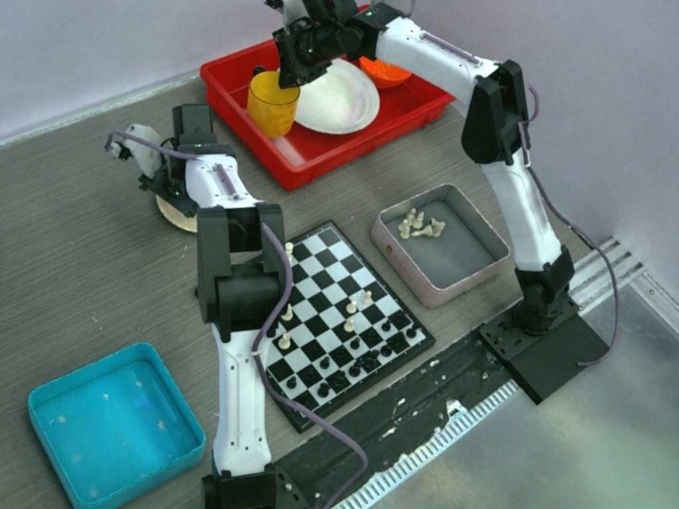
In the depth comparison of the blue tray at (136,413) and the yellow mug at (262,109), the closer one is the blue tray.
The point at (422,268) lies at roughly 142 cm from the camera.
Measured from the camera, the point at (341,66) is 161 cm away.
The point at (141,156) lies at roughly 118 cm from the camera.
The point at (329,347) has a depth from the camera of 127 cm.
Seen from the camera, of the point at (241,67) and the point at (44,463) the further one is the point at (241,67).
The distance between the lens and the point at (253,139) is 145 cm.
